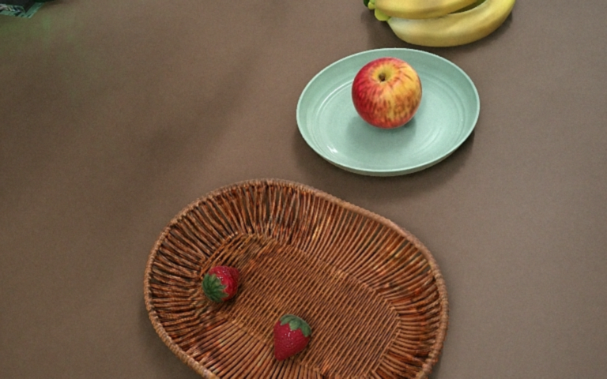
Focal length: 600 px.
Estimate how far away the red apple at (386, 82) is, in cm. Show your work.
Physical size: about 7.5 cm
Endpoints: (386, 56), (386, 128)
Size in pixels = 128 - 56 = 72 px
Depth = focal length * physical size / size in pixels = 600 * 7.5 / 72 = 62.5 cm
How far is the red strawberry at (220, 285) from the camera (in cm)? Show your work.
Physical size: about 3.2 cm
Endpoints: (220, 266), (220, 302)
Size in pixels = 302 - 266 = 36 px
Depth = focal length * physical size / size in pixels = 600 * 3.2 / 36 = 53.3 cm
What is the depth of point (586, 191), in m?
0.58
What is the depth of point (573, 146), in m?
0.62
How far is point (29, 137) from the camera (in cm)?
75.9
